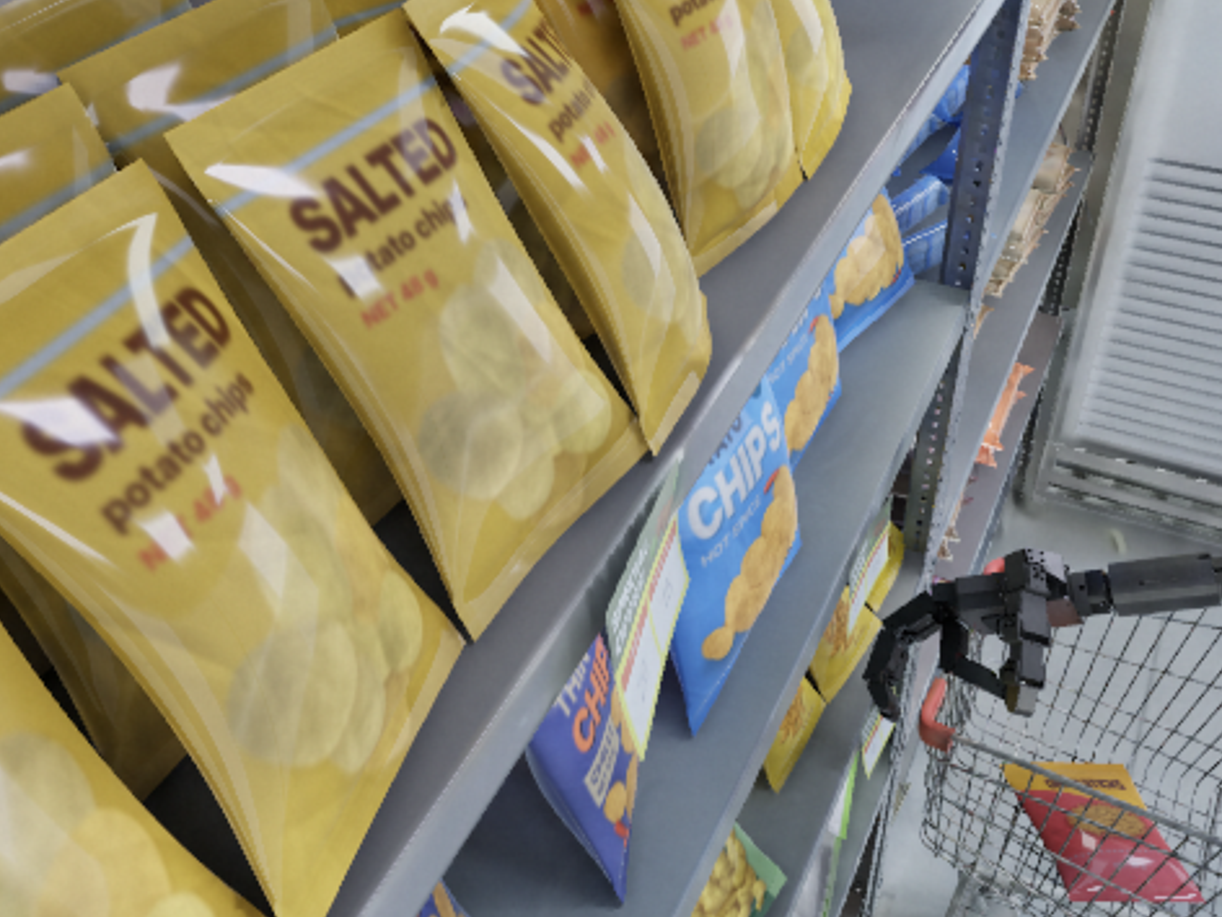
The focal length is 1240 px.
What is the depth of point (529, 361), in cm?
45.0
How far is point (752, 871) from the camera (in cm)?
111.8
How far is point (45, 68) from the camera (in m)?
0.433
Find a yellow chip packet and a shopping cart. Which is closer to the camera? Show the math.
Yellow chip packet: at (399, 306), depth ≈ 41.3 cm
Shopping cart: at (979, 897), depth ≈ 196.7 cm
Compare the depths: 41.3 < 196.7
Answer: yellow chip packet
